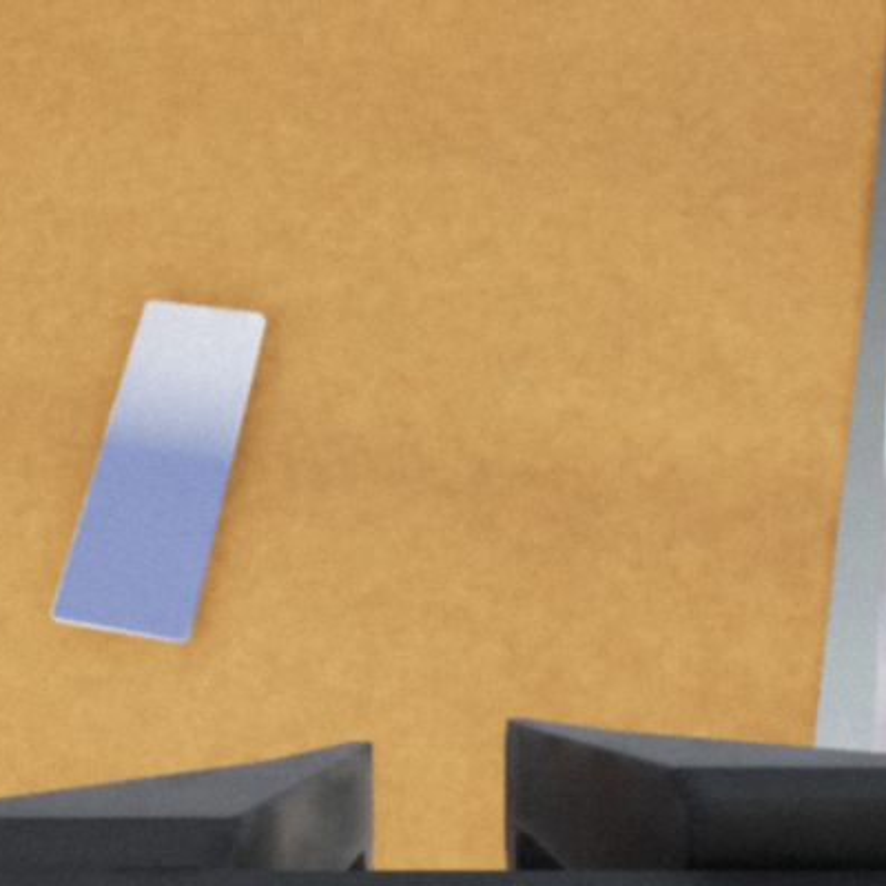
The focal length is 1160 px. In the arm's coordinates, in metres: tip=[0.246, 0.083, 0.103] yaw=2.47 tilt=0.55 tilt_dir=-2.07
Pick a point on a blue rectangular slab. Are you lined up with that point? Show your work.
Blue rectangular slab: pixel (189, 399)
Spot straight below the gripper: (466, 811)
Offset right in the image ≈ -0.046 m
Offset up in the image ≈ 0.067 m
Image right, in the arm's axes = (cos(yaw), sin(yaw)) = (cos(2.47), sin(2.47)) = (-0.783, 0.622)
Image up, in the arm's axes = (-sin(yaw), cos(yaw)) = (-0.622, -0.783)
Move = offset right × image right + offset up × image up = -0.046 × (-0.783, 0.622) + 0.067 × (-0.622, -0.783) = (-0.006, -0.081) m
New position = tip + move = (0.246, 0.083) + (-0.006, -0.081) = (0.240, 0.002) m
Length of the move = √((-0.006)² + (-0.081)²) = 0.081 m
Lined up (within 0.02 m)? 0.081 ≥ 0.02, so no
